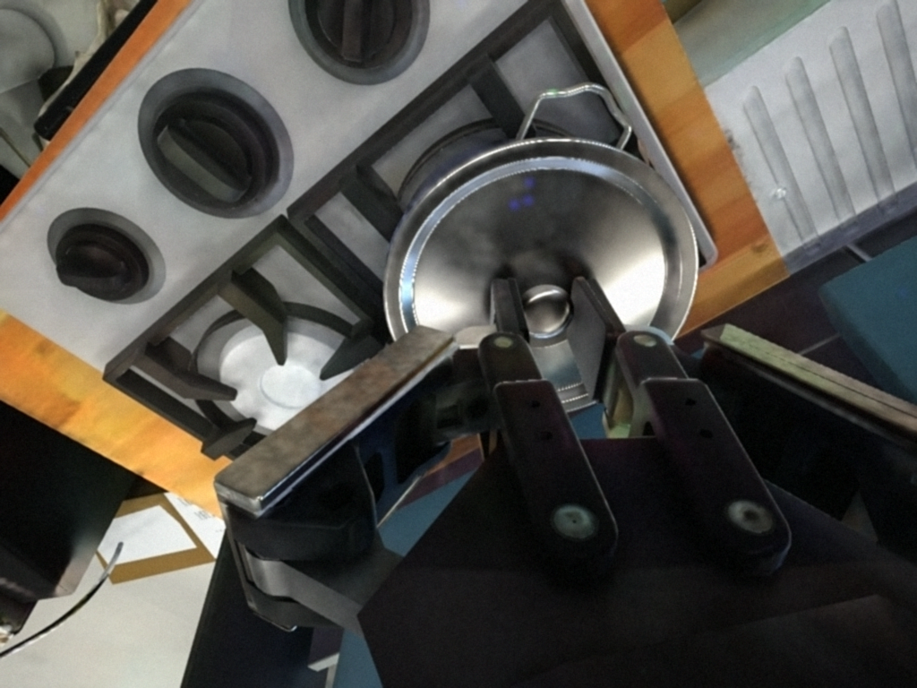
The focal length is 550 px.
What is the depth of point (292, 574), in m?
0.086
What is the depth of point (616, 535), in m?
0.077
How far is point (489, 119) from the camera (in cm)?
22.2
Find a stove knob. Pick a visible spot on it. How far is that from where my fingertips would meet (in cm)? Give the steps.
Where the fingertips would meet: pixel (541, 304), depth ~ 17.3 cm
Stove knob: pixel (232, 159), depth ~ 21.5 cm
Forward = object depth - fingertip depth = 21.5 - 17.3 = 4.2 cm
Right of the fingertips ~ -11.4 cm
Down from the fingertips ~ -6.0 cm
Total distance = sqrt(forward**2 + right**2 + down**2) = sqrt(4.2**2 + (-11.4)**2 + (-6.0)**2) = 13.5 cm
